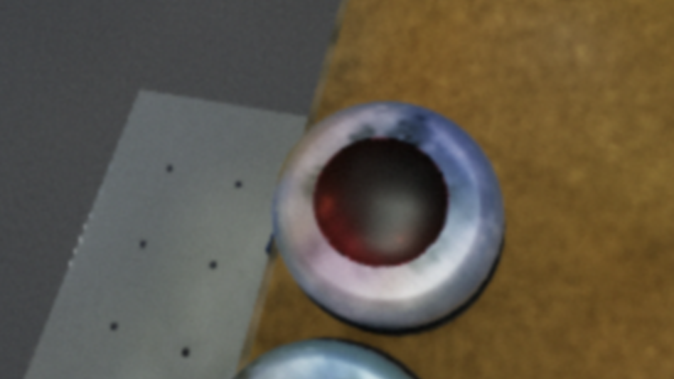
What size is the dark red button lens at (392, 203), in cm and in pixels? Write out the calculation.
True size ≈ 3.7 cm
Endpoints: (314, 203), (447, 203)
Apparent size = 447 − 314 = 133 px
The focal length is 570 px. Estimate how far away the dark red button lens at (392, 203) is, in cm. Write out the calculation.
Depth = focal length × true size ÷ apparent size = 570 × 3.7 ÷ 133 = 15.9 cm
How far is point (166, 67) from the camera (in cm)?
178.1
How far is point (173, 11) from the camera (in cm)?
185.8
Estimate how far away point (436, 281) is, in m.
0.152
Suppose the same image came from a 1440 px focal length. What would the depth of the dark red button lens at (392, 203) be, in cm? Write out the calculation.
Depth = focal length × true size ÷ apparent size = 1440 × 3.7 ÷ 133 = 40.1 cm
